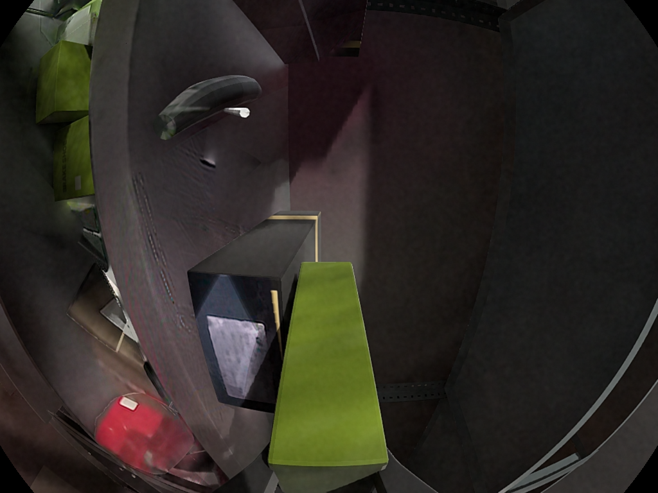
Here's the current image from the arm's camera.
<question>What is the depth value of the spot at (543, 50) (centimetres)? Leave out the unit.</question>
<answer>25.7</answer>
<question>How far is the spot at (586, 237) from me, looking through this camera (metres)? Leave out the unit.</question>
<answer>0.248</answer>
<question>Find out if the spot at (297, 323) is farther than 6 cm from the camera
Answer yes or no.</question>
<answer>yes</answer>
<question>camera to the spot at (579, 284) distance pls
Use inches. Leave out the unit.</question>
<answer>10.2</answer>
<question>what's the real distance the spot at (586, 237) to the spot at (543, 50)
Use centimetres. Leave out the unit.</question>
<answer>32.6</answer>
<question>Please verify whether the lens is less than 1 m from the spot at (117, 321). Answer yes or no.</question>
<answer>yes</answer>
